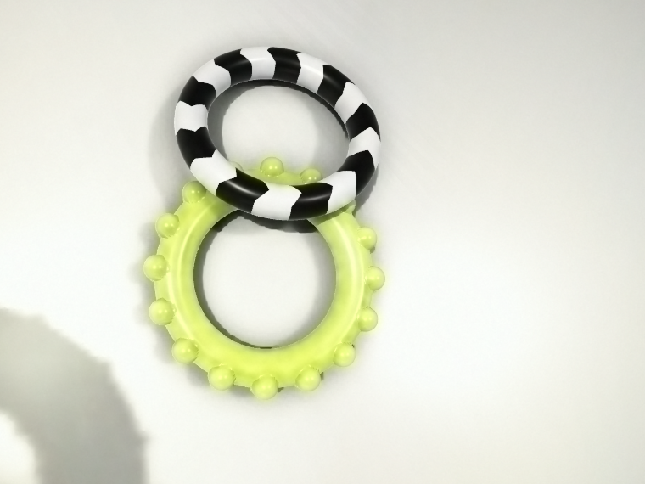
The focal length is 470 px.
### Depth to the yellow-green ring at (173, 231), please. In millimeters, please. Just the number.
121

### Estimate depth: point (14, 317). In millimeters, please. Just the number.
117

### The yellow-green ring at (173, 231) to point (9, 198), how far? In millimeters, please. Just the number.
49

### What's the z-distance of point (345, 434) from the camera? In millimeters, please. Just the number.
136

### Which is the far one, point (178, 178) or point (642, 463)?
point (642, 463)

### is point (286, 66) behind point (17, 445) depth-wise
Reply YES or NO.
YES.

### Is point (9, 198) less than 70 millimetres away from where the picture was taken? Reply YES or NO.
NO.

